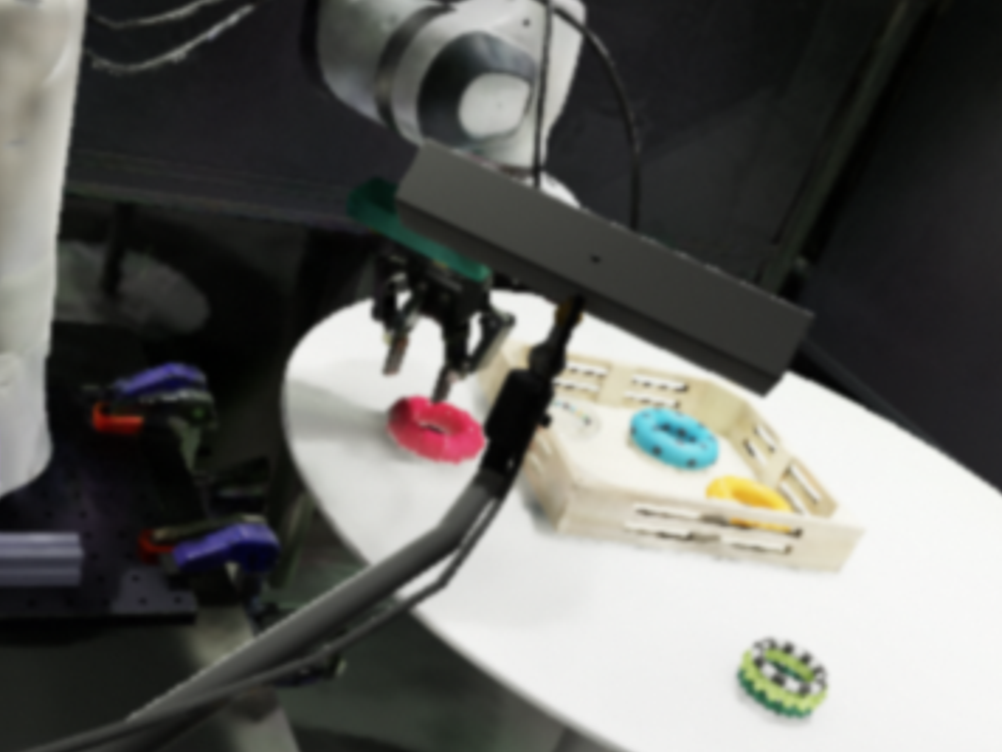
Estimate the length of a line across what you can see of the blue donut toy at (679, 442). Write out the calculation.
Physical size ≈ 9.8 cm
Edge pixels: (630, 417), (717, 461)
Apparent size = √((717 - 630)² + (461 - 417)²) = 97 px
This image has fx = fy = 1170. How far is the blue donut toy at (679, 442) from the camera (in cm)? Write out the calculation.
Distance = focal length · physical size / apparent size = 1170 · 9.8 / 97 = 118.2 cm
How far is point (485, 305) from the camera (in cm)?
101.6
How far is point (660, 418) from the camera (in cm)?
123.8
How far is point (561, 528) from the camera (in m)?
1.025
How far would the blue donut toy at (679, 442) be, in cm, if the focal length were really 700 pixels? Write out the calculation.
Distance = focal length · physical size / apparent size = 700 · 9.8 / 97 = 70.7 cm
